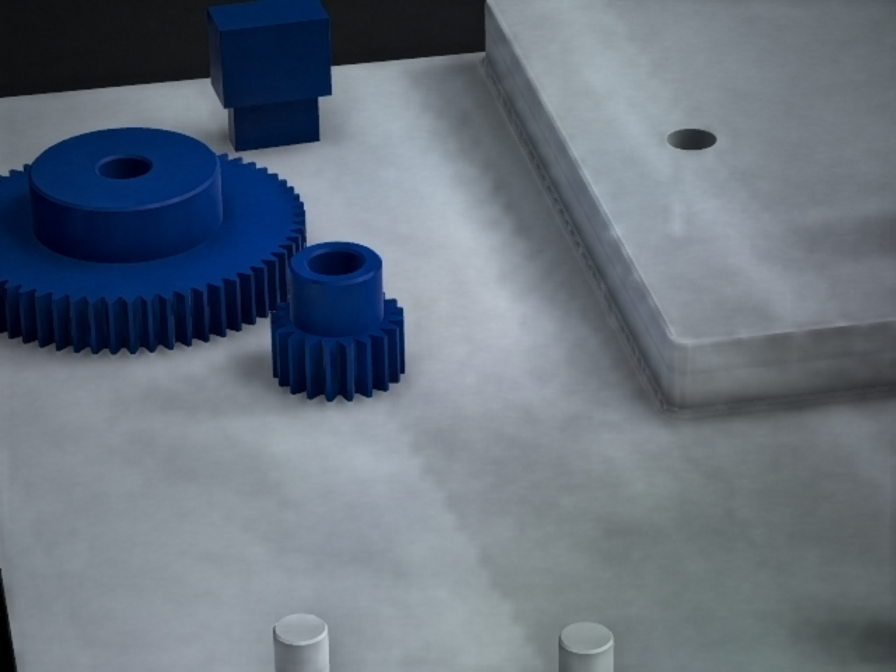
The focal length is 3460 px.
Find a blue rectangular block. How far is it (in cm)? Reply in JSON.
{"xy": [276, 108], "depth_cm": 65.6}
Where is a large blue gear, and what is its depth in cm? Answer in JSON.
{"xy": [158, 226], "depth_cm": 59.5}
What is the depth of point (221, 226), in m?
0.608
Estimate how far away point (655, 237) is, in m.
0.594
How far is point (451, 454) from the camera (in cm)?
55.7
